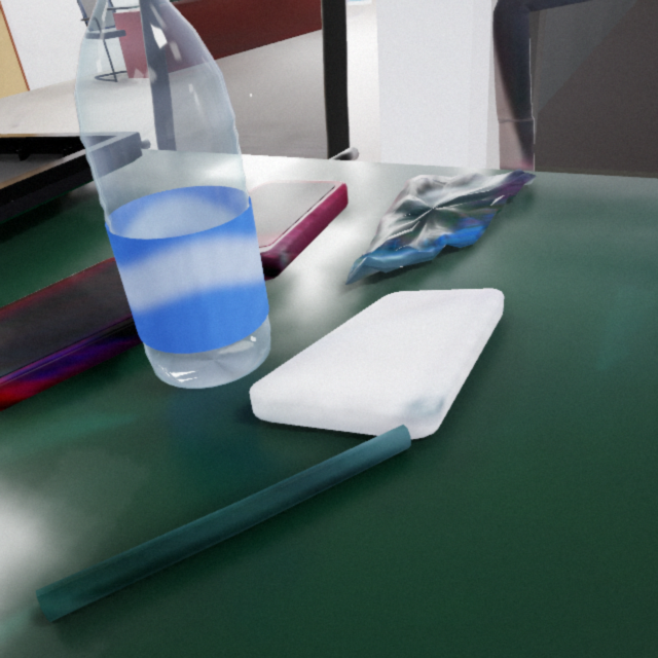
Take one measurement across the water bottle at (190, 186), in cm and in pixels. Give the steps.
Actual span ~ 6.4 cm
Opposite edges: (100, 203), (245, 177)
Span in the image = sqrt((245 - 100)**2 + (203 - 177)**2) = 147 px
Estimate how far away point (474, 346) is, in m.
0.298
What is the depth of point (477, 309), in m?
0.320
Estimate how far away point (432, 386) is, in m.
0.267
